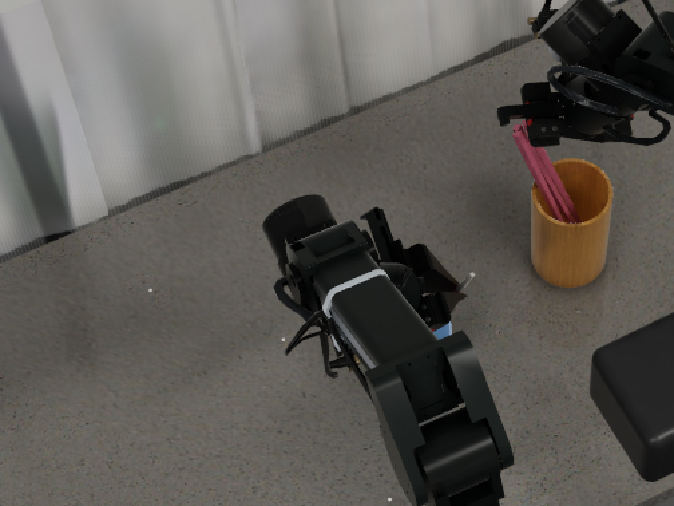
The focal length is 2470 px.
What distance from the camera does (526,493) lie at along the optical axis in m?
2.476

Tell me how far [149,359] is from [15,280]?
0.176 metres

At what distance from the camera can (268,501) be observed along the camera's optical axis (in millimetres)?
2486

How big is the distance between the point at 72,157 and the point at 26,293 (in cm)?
15.6

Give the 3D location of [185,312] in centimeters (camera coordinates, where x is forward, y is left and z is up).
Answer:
(260.2, 15.9, -6.2)

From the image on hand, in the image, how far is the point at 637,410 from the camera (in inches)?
80.71

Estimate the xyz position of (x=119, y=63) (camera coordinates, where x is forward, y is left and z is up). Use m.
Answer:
(2.547, 0.223, 0.194)

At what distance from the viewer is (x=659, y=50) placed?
6.919 ft

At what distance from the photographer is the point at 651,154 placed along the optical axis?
2674mm

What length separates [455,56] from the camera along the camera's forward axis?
109.95 inches

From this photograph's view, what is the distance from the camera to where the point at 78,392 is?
256.0cm

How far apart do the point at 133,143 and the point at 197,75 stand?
12.5 cm

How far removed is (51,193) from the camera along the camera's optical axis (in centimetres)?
264.1

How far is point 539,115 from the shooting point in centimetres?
227.6

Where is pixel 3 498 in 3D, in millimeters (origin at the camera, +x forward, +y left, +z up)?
(2503, 335, -247)
